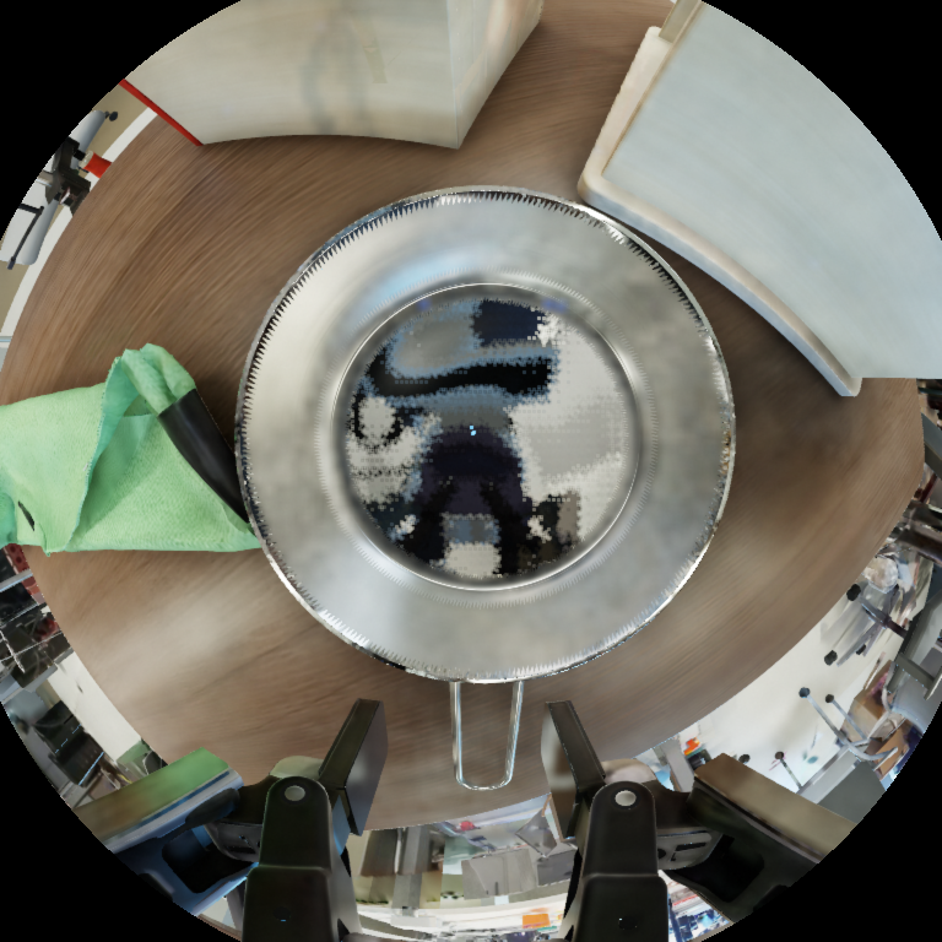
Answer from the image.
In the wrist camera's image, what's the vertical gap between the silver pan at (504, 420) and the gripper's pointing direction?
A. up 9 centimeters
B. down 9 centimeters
A
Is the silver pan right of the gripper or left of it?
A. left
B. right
B
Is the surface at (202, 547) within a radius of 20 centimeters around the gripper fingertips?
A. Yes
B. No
A
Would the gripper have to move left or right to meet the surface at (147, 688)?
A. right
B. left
B
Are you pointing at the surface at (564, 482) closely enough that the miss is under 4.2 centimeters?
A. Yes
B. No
B
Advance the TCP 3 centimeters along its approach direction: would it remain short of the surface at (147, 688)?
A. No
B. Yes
B
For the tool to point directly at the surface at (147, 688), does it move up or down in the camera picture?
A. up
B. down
B
